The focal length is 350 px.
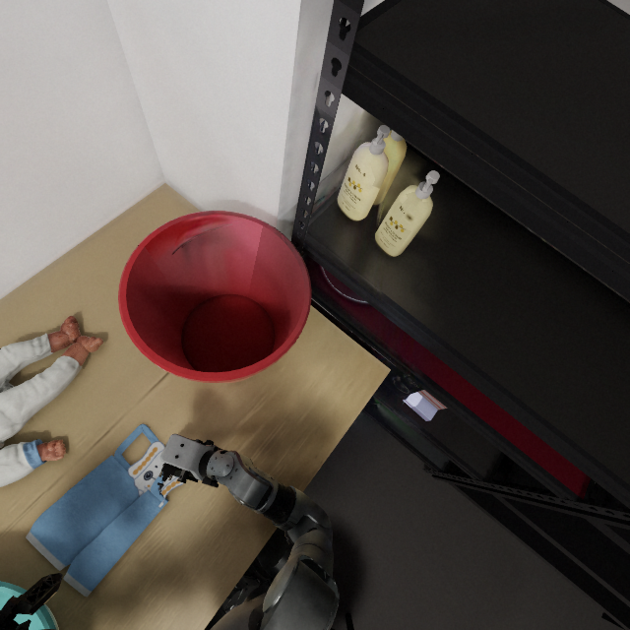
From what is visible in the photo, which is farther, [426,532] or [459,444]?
[426,532]

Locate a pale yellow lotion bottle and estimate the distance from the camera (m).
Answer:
(360, 191), 0.667 m

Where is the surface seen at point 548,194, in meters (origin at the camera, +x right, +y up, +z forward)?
(0.228, 0.118, 0.342)

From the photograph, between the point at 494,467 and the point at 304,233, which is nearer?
the point at 304,233

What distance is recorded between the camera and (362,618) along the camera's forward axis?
4.346 feet

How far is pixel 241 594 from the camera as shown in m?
1.079

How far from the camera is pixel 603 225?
33.3 cm

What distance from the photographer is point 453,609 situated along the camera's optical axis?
138.4 cm

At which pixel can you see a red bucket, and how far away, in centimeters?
(250, 312), 89.1 centimeters

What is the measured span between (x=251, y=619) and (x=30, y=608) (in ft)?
0.947

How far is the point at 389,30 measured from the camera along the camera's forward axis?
38.5 centimetres

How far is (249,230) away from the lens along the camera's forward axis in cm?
68.1

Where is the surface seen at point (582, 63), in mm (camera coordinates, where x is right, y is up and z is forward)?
(325, 305, 426)

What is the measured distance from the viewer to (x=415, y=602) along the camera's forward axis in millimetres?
1371

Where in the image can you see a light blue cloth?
(95,547)

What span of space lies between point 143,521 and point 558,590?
1739 millimetres

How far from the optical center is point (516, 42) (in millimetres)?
418

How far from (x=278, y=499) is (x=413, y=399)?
696mm

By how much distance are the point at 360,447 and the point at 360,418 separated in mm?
121

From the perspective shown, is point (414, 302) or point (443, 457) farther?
point (443, 457)

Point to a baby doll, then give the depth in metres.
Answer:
(18, 402), 0.682 metres
